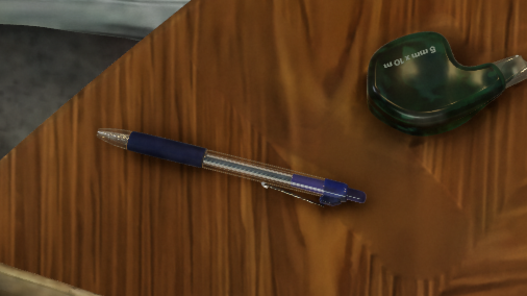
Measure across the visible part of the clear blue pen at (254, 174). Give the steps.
Physical size ≈ 14.0 cm
Endpoints: (96, 134), (363, 202)
Size in pixels = √((363 − 96)² + (202 − 134)²) = 276 px
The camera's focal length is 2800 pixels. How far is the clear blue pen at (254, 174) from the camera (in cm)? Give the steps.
Distance = focal length × physical size / size in pixels = 2800 × 14.0 / 276 = 142.0 cm
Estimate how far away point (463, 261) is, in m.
1.408
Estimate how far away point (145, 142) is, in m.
1.417
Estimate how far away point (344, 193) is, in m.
1.410
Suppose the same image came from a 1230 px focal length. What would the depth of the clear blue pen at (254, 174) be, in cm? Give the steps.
Distance = focal length × physical size / size in pixels = 1230 × 14.0 / 276 = 62.4 cm
